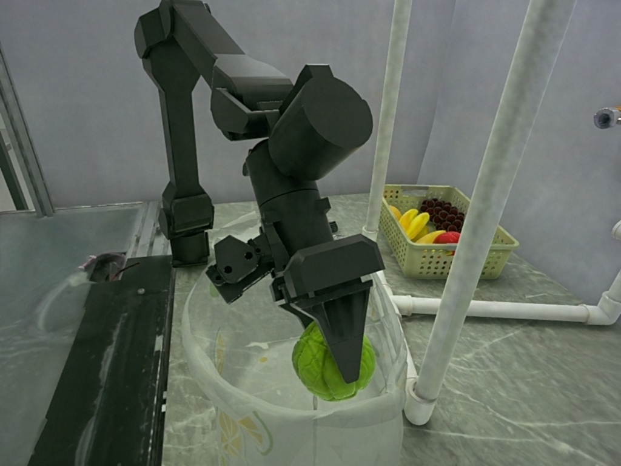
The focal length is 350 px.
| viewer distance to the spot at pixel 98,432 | 388 millimeters. |
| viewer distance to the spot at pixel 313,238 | 290 millimeters. |
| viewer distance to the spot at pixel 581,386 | 478 millimeters. |
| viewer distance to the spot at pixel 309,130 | 231 millimeters. |
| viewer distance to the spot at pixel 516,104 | 239 millimeters. |
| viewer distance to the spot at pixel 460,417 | 429 millimeters. |
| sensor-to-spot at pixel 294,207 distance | 293 millimeters. |
